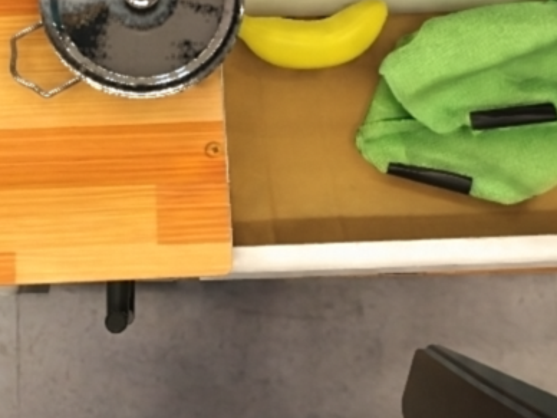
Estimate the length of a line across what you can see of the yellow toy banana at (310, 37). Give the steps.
True span ≈ 8.1 cm
Endpoints: (248, 45), (381, 28)
Apparent span = √((381 − 248)² + (45 − 28)²) = 134 px
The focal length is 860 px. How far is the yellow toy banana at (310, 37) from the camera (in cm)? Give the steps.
Depth = focal length × true span ÷ apparent span = 860 × 8.1 ÷ 134 = 52.0 cm
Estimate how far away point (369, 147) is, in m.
0.518
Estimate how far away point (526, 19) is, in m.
0.490
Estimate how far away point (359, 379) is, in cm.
95.3
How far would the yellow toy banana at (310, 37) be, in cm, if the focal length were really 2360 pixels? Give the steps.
Depth = focal length × true span ÷ apparent span = 2360 × 8.1 ÷ 134 = 142.7 cm
